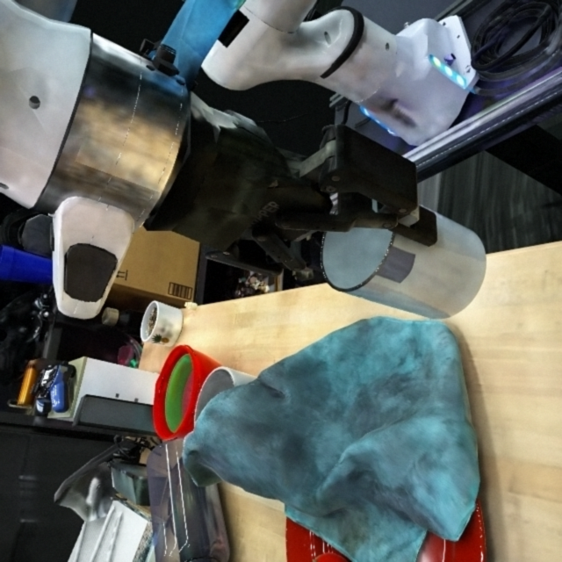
Seen from the camera, the spot at pixel (387, 225) lies at a depth of 0.316 metres.
In this image, the depth of the spot at pixel (487, 548) is roughly 0.450 metres.
The vector from the teal cloth at pixel (393, 391) to the small white bowl at pixel (169, 335) has a length of 0.615 metres.
In the comparison between the small white bowl at pixel (169, 335) and the spot at pixel (171, 414), the closer to the camera is the spot at pixel (171, 414).
Seen from the camera, the spot at pixel (550, 436) lies at a depth of 0.433 metres.
